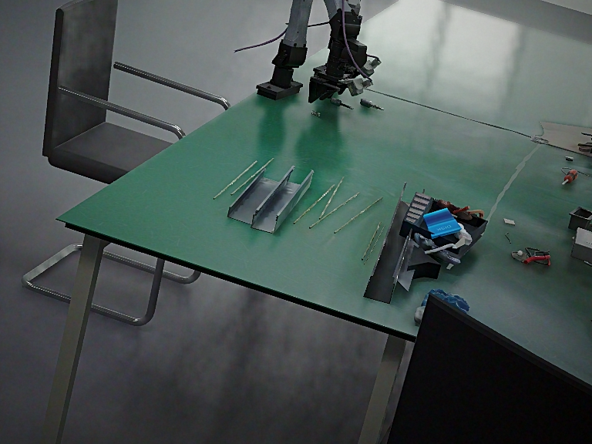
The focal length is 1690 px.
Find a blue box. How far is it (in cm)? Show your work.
Position in the image: (447, 226)
Edges: (427, 227), (454, 219)
Size in the image = √((454 - 427)² + (227 - 219)²) = 28 px
Physical size ≈ 7.4 cm
Depth = focal length × physical size / size in the image = 1690 × 7.4 / 28 = 446.6 cm
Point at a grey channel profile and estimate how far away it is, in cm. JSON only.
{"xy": [276, 214], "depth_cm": 424.3}
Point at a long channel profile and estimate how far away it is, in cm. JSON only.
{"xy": [396, 267], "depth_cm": 401.1}
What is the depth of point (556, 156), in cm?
552.0
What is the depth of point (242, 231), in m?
4.068
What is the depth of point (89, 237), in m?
3.953
